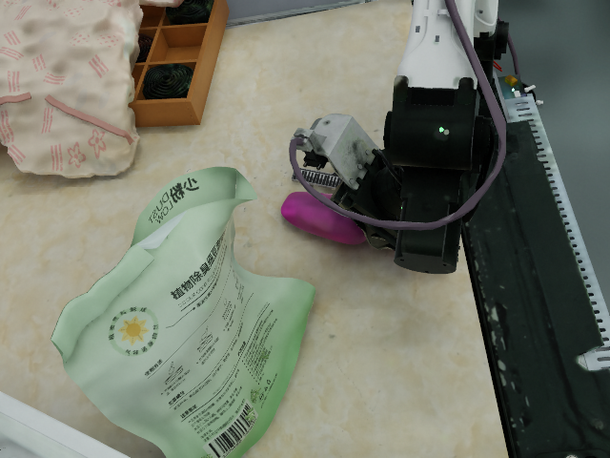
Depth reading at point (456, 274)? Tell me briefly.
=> Depth: 756 mm.
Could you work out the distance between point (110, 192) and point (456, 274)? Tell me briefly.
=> My estimate is 496 mm.
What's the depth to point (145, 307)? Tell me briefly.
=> The depth is 595 mm.
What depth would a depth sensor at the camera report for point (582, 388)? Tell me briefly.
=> The camera is 658 mm from point (582, 388).
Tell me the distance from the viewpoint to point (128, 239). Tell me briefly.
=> 865 mm.
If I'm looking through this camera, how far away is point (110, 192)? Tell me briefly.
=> Maybe 919 mm.
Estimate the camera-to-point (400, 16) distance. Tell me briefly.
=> Looks like 1037 mm.
